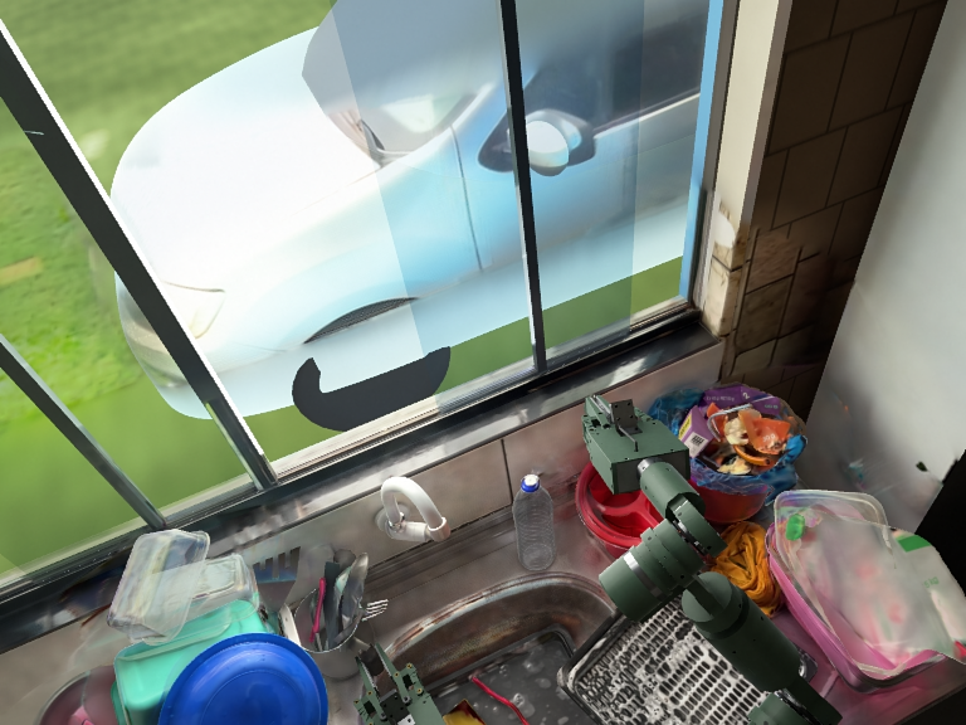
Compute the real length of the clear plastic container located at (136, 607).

about 150 mm

